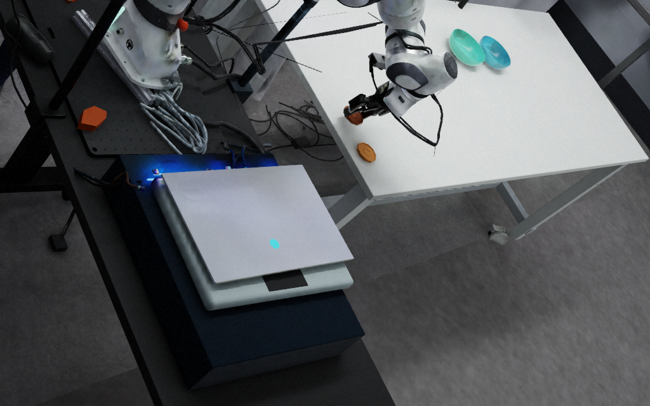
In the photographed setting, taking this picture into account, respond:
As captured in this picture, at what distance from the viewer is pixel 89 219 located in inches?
74.01

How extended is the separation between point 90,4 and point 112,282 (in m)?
0.77

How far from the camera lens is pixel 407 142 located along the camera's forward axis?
274.8 cm

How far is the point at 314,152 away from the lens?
149.05 inches

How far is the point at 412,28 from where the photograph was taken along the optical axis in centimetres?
233.6

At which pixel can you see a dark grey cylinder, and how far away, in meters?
(26, 36), 2.015 meters

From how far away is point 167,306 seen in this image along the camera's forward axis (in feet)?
5.94

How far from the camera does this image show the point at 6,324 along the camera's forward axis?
2.50 metres

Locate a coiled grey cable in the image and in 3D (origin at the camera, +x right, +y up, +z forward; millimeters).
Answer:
[171, 105], at (-348, 221, 2163)

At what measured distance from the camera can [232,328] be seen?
1.81 m

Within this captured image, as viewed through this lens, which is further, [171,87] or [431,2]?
[431,2]

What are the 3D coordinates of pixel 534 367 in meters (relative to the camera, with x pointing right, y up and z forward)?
(0.843, -0.662, 3.832)

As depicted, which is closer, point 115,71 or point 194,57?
point 115,71

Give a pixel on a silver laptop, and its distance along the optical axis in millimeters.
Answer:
(219, 214), 1902 millimeters

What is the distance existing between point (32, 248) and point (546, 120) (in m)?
1.83

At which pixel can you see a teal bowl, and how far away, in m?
(494, 47), 3.459 m

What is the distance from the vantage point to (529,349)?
388.1cm

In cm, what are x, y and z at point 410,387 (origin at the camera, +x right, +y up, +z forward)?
(29.7, -64.0, 331.2)

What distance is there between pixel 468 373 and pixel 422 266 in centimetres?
46.9

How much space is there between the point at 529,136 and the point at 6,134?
5.613ft

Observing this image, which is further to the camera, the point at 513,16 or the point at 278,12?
the point at 513,16
